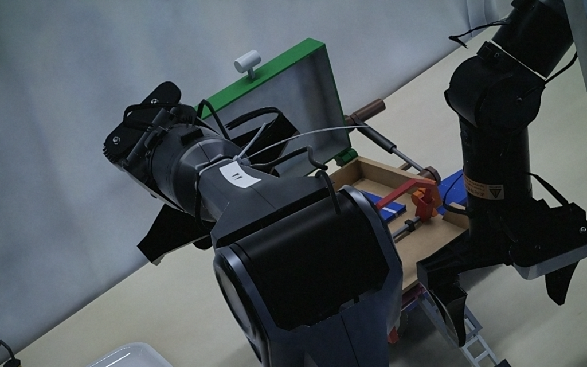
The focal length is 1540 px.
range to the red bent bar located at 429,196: 1.50 meters
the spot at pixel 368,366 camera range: 0.90 meters
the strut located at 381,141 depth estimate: 1.62 meters
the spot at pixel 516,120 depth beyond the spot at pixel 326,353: 0.38 meters
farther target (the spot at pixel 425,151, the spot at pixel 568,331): the spot at pixel 425,151
